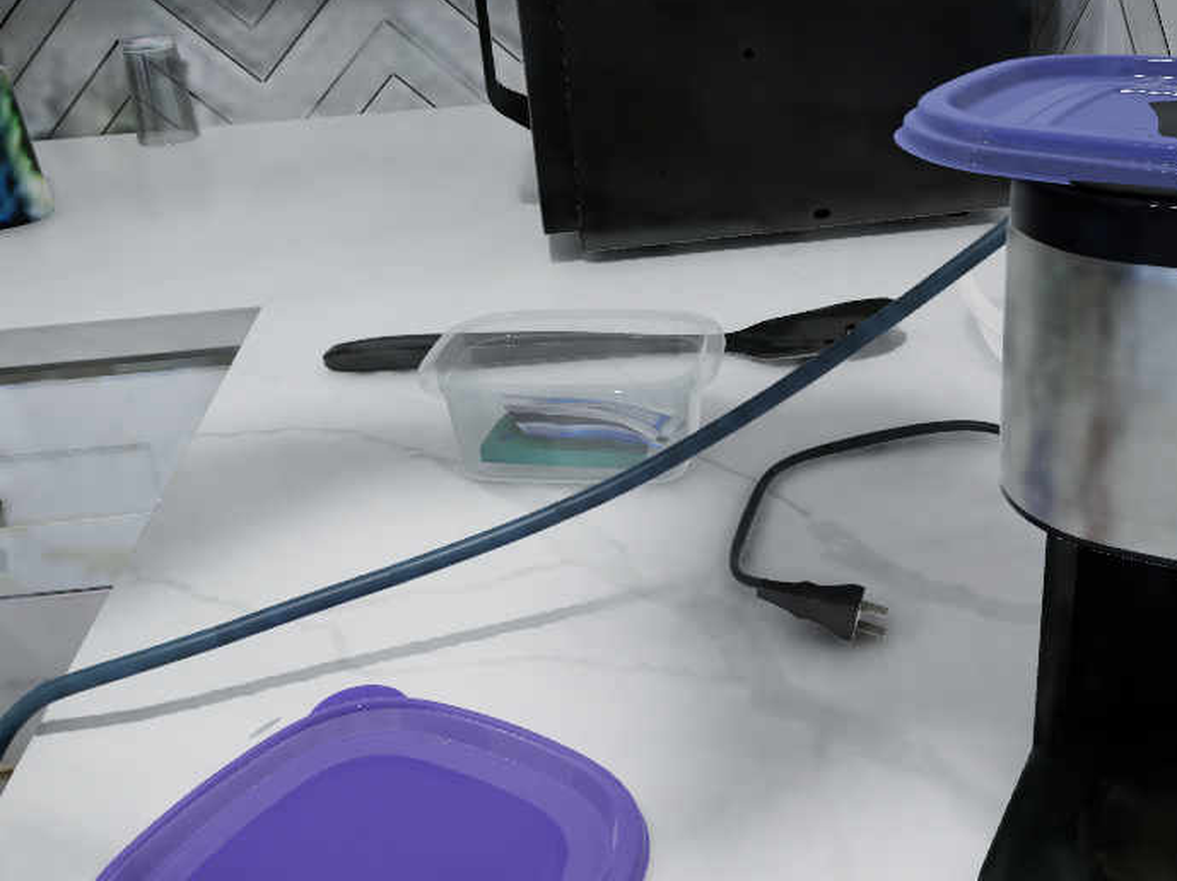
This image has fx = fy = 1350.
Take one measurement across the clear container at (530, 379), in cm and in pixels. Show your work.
Actual span: about 13.5 cm
Edges: (433, 396), (699, 396)
Span in pixels = 699 - 433 = 266 px
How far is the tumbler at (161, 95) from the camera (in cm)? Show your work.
Actual span: about 12.2 cm
Edges: (152, 37), (170, 144)
Span in pixels = sqrt((170 - 152)^2 + (144 - 37)^2) = 109 px
Distance from the camera = focal length * actual span / span in pixels = 1350 * 12.2 / 109 = 151.1 cm
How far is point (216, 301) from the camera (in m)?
1.009
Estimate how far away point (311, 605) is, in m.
0.542
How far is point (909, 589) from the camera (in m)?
0.597
